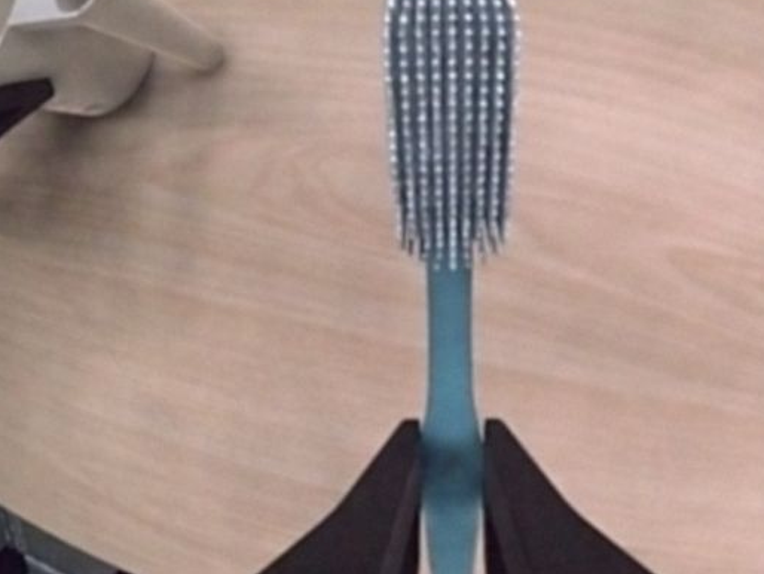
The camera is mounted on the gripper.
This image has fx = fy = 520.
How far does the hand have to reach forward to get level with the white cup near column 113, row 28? Around 92 mm
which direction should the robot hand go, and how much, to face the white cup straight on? 112 mm left, then 84 mm up
